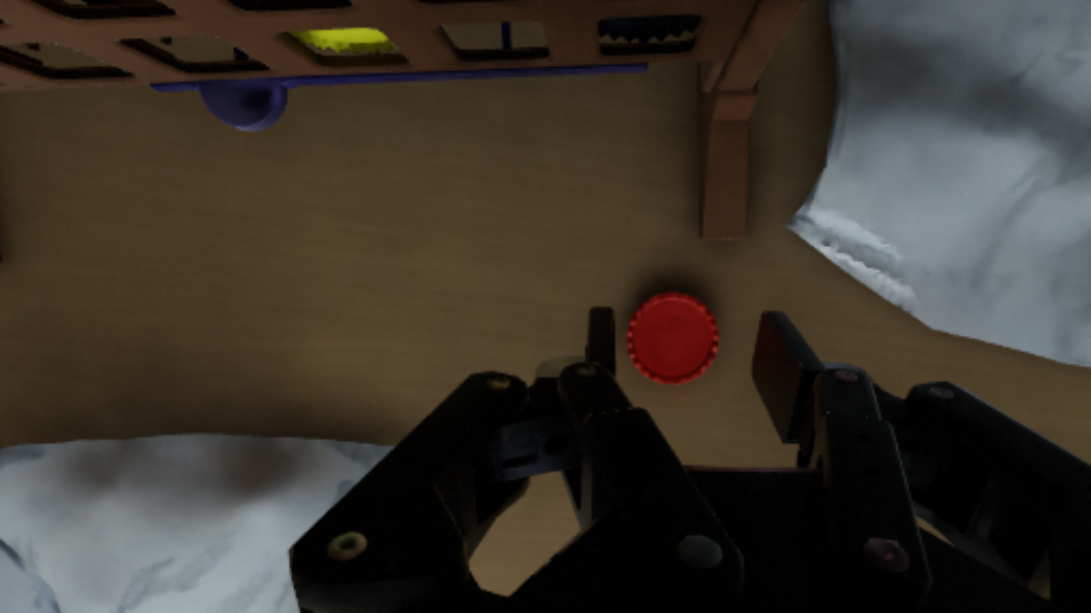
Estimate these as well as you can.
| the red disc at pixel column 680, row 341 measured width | 3.2 centimetres |
